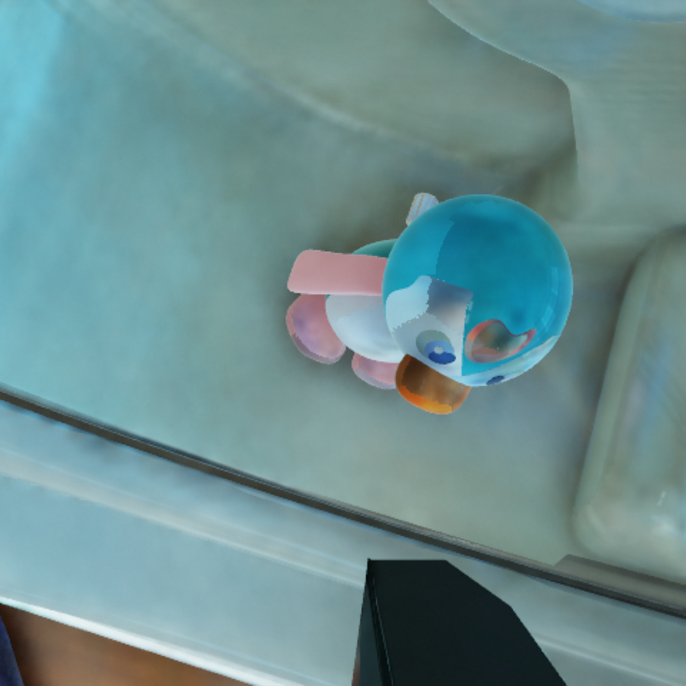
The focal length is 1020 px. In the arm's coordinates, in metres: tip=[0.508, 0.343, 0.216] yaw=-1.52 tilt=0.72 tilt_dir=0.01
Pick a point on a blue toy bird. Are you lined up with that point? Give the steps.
Blue toy bird: pixel (495, 295)
Spot straight below the gripper: (158, 583)
Offset right in the picture ~ 0.058 m
Offset up in the picture ~ 0.049 m
Picture right, in the arm's axes = (cos(yaw), sin(yaw)) = (cos(-1.52), sin(-1.52)) = (0.051, -0.999)
Picture up, in the arm's axes = (-sin(yaw), cos(yaw)) = (0.999, 0.051)
Move = offset right * picture right + offset up * picture up = 0.058 * (0.051, -0.999) + 0.049 * (0.999, 0.051) = (0.052, -0.055) m
New position = tip + move = (0.508, 0.343) + (0.052, -0.055) = (0.560, 0.288) m
Length of the move = sqrt(0.052**2 + (-0.055)**2) = 0.076 m
Lined up (within 0.02 m)? 0.076 >= 0.02, so no
